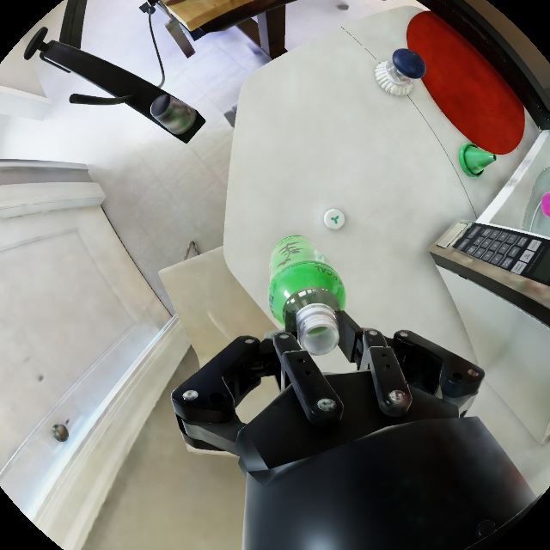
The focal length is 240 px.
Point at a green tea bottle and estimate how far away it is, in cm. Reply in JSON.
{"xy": [320, 296], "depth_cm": 16.7}
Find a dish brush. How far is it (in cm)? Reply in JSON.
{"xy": [401, 82], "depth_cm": 25.5}
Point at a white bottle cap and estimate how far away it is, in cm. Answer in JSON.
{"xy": [331, 216], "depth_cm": 34.9}
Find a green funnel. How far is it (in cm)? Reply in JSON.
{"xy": [473, 158], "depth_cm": 29.1}
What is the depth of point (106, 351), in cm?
72.0
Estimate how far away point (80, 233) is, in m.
0.83
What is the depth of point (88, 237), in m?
0.87
